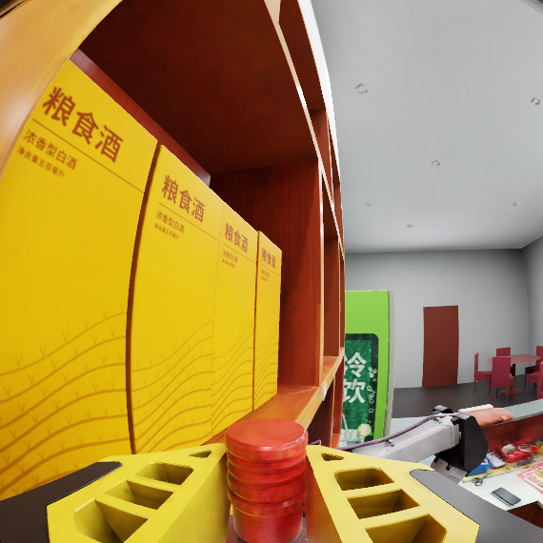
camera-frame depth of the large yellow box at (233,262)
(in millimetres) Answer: approx. 273 mm
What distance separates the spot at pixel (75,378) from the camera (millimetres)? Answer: approx. 96 mm
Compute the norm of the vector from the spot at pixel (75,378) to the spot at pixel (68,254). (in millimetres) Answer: approx. 58 mm
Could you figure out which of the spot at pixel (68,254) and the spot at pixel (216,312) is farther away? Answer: the spot at pixel (216,312)
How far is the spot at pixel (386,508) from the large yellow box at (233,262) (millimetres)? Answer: approx. 251 mm
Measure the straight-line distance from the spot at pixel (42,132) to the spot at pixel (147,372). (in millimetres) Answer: approx. 142 mm
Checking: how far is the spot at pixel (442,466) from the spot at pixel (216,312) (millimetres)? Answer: approx. 474 mm
